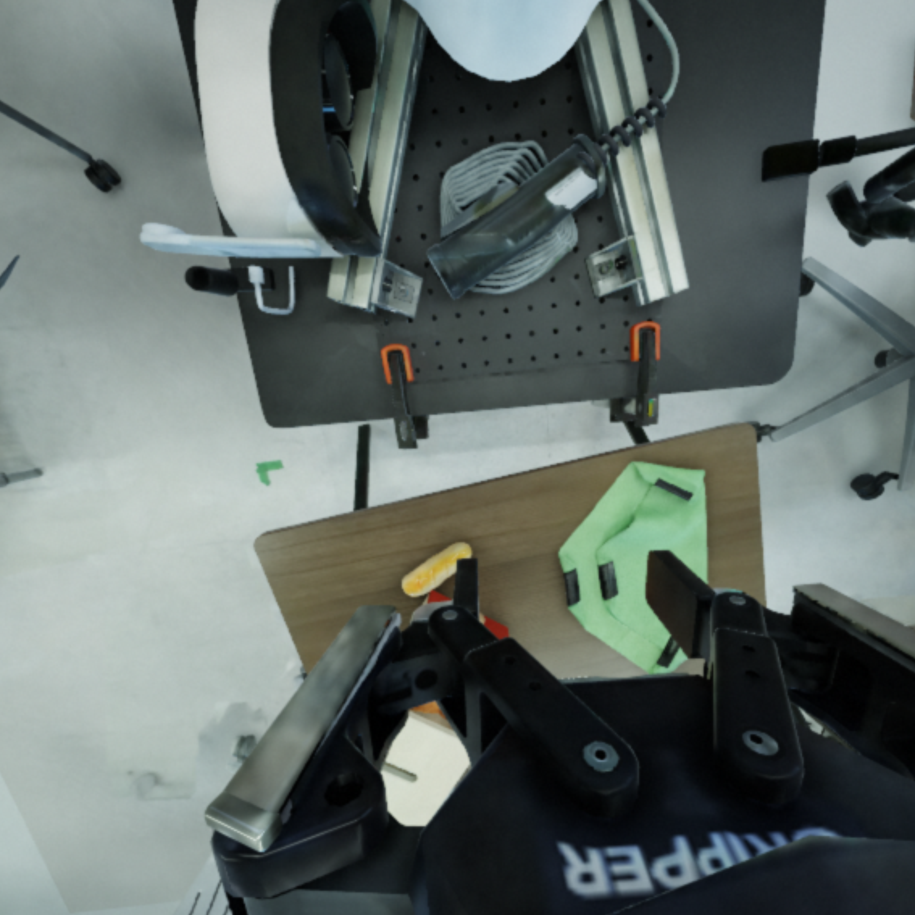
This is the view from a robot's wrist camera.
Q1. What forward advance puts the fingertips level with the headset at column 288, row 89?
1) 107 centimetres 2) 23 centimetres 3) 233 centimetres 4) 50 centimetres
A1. 2)

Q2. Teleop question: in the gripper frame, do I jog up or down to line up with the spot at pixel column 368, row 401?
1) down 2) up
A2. 2)

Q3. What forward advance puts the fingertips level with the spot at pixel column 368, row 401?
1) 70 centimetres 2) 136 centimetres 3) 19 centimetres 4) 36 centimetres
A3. 4)

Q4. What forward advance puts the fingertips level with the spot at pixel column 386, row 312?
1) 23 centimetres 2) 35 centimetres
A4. 2)

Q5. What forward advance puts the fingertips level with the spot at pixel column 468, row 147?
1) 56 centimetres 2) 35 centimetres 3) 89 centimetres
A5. 2)

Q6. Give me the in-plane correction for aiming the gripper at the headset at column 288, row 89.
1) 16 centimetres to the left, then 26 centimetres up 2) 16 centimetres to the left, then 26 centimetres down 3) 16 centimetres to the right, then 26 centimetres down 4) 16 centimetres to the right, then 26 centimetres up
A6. 1)

